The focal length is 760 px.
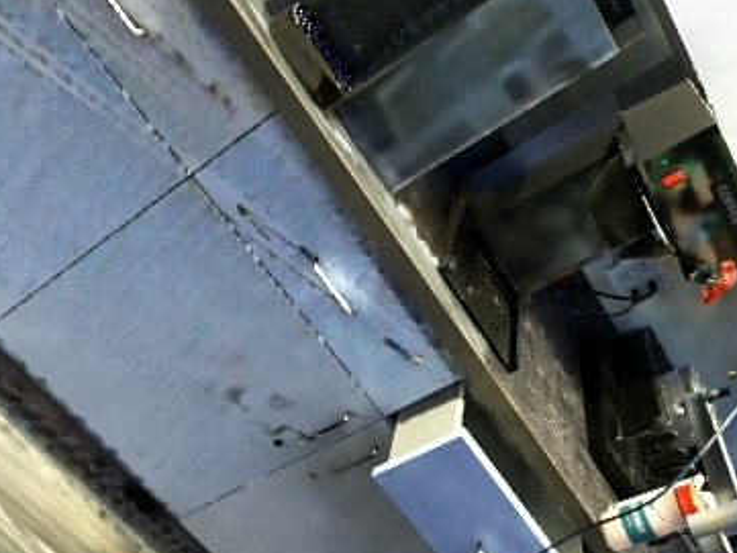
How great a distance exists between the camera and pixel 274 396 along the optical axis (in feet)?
4.270

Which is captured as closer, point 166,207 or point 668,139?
point 668,139

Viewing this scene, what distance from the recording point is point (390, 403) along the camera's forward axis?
4.168 feet

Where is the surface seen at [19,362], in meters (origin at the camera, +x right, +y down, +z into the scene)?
(-0.617, 0.157, 1.352)

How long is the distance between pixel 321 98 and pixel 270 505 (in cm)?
76.7

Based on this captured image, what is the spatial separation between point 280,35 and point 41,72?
0.342 metres

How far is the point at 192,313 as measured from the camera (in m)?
1.250

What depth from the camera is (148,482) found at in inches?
56.71

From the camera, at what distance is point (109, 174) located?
1162 mm

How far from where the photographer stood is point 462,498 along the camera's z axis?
1.148 meters

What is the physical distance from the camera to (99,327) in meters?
1.291

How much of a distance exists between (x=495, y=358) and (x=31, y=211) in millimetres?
768

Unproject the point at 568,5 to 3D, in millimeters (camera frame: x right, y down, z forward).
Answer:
(257, -341, 1020)

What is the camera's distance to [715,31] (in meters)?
1.205

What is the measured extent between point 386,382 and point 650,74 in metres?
0.715

